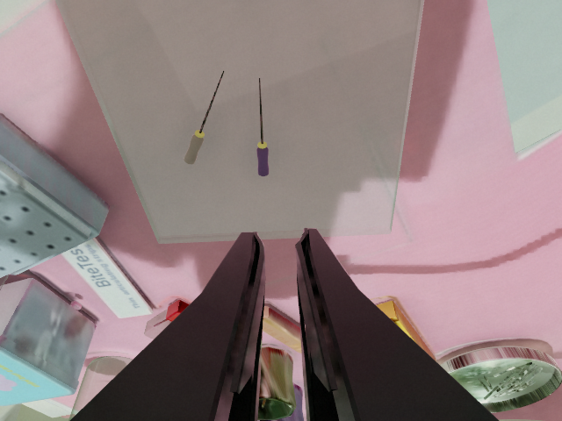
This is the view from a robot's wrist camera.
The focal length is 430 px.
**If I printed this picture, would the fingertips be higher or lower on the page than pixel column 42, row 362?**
In the picture, the fingertips appear higher than pixel column 42, row 362.

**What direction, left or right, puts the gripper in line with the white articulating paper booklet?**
The white articulating paper booklet is positioned to the gripper's left.

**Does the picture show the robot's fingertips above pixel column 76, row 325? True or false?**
True.

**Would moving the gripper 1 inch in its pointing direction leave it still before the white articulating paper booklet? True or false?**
True.

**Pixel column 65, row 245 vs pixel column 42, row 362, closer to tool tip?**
Between pixel column 65, row 245 and pixel column 42, row 362, my fingertips are closest to pixel column 65, row 245.

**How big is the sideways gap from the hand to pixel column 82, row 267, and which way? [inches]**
The TCP must translate sideways to align with pixel column 82, row 267, by 3.4 inches left.

